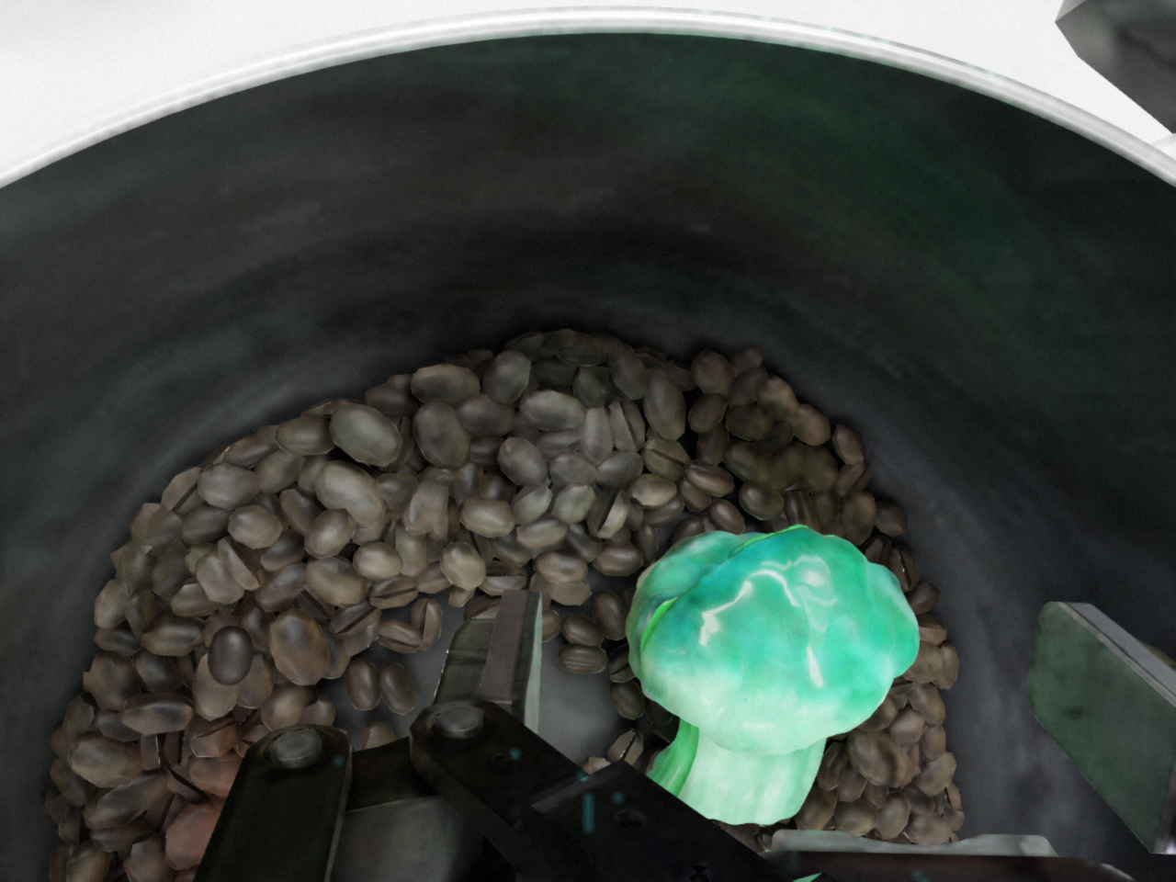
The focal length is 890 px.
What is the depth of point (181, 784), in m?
0.168
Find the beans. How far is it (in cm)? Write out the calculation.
Position in the image: (598, 499)
Endpoints: (580, 332), (613, 534)
Size in pixels = sqrt((613 - 580)^2 + (534 - 332)^2) = 205 px
Physical size: about 4.1 cm
Depth = focal length * physical size / size in pixels = 890 * 4.1 / 205 = 17.8 cm
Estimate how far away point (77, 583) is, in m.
0.164
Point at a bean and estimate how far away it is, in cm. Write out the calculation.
Position in the image: (231, 642)
Endpoints: (230, 624), (230, 686)
Size in pixels = 686 - 624 = 62 px
Physical size: about 1.1 cm
Depth = focal length * physical size / size in pixels = 890 * 1.1 / 62 = 15.8 cm
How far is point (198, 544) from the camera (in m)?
0.167
